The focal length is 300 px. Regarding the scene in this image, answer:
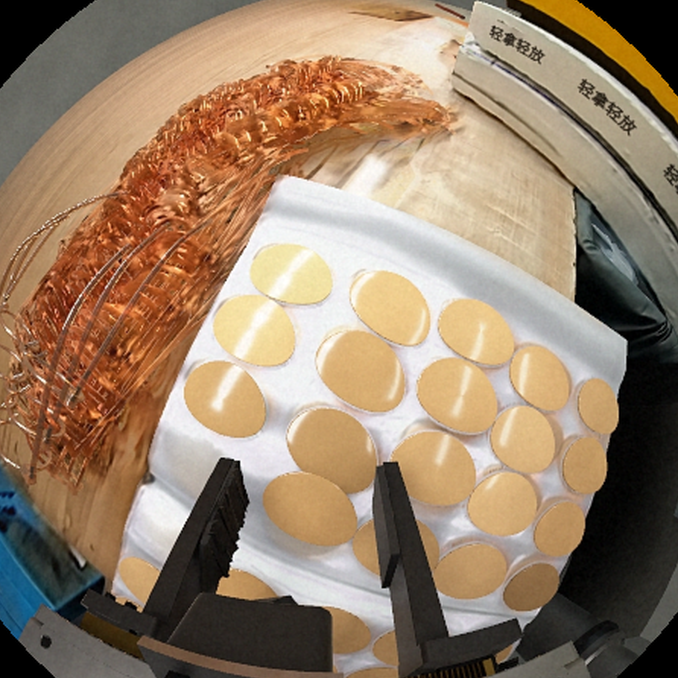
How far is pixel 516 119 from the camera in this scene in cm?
26.5

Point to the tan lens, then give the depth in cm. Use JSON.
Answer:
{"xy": [329, 508], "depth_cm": 12.4}

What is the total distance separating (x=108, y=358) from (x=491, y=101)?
1.646ft

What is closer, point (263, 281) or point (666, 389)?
point (263, 281)

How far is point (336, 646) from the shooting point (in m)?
0.10

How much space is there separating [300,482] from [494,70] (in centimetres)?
48.3

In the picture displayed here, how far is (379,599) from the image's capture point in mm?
119

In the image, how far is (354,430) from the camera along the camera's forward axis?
138mm

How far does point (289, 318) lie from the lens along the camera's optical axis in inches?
6.08

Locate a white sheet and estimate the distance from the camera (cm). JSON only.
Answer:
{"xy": [548, 324], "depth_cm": 15.5}

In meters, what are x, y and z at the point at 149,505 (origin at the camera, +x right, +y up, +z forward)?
(-0.110, -0.095, 0.126)

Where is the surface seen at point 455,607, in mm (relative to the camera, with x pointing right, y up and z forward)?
(70, -156, 112)

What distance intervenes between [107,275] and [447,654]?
0.894 feet

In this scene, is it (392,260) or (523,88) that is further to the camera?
(523,88)

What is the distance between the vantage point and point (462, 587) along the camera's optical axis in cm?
11.1

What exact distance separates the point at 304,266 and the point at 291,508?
128 millimetres

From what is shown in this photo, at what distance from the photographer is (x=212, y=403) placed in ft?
0.46

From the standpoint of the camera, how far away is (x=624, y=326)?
0.26 meters

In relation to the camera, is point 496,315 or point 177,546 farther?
point 496,315
